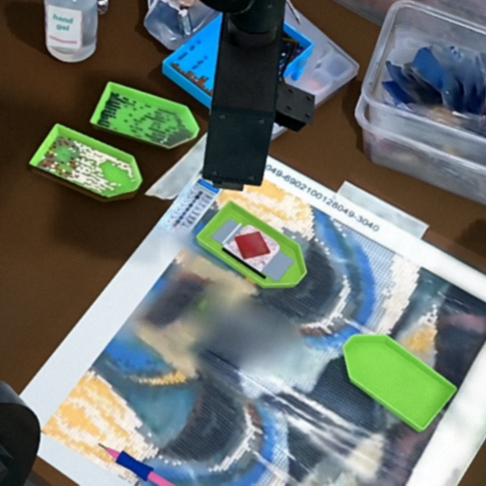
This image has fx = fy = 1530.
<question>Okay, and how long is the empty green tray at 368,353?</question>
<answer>The span of the empty green tray at 368,353 along its longest direction is 0.1 m.</answer>
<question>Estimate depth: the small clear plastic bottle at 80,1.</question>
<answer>The small clear plastic bottle at 80,1 has a depth from the camera of 1.3 m.</answer>
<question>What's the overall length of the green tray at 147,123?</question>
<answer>At full length, the green tray at 147,123 measures close to 0.1 m.</answer>
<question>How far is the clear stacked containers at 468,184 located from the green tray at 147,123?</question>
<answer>In the real scene, the clear stacked containers at 468,184 and the green tray at 147,123 are separated by 0.3 m, point to point.</answer>
